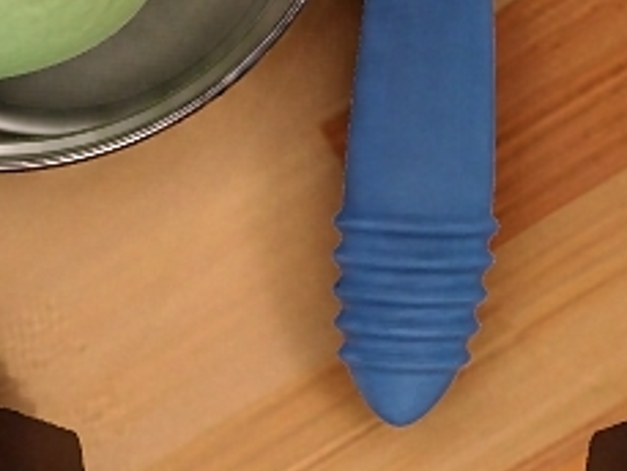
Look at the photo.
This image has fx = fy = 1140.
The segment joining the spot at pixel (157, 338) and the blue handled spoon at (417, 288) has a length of 2 inches.
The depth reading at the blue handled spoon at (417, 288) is 6 inches.
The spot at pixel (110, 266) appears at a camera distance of 7 inches.
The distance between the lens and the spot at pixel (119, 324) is 7 inches.
